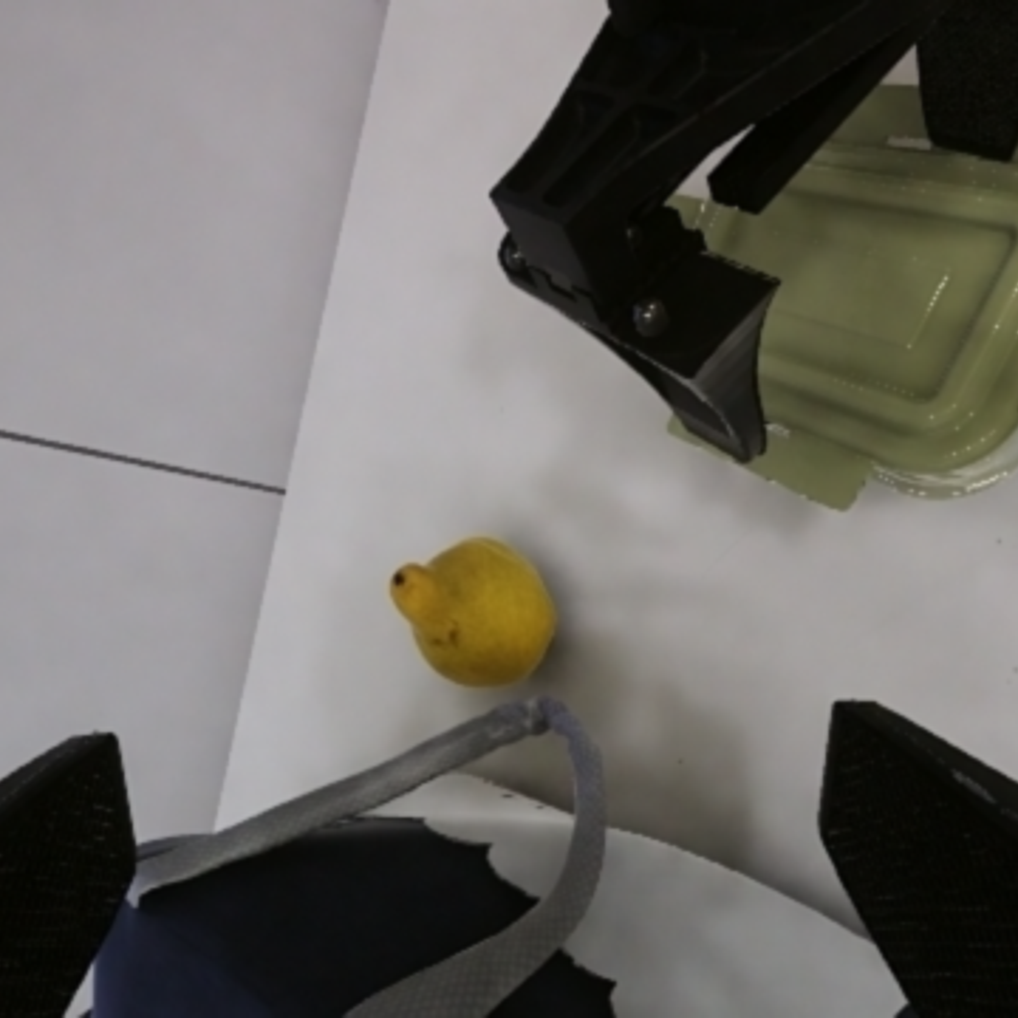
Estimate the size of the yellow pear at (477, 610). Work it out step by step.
Actual size ~ 7.1 cm
Edge pixels: (447, 550), (513, 683)
Size in the image = sqrt((513 - 447)**2 + (683 - 550)**2) = 148 px
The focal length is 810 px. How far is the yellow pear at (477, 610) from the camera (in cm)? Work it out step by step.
Distance = focal length * actual size / size in the image = 810 * 7.1 / 148 = 38.9 cm
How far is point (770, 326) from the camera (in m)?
0.29
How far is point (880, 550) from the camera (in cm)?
31.0
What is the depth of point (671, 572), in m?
0.37
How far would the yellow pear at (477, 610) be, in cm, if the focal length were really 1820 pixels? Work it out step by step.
Distance = focal length * actual size / size in the image = 1820 * 7.1 / 148 = 87.3 cm
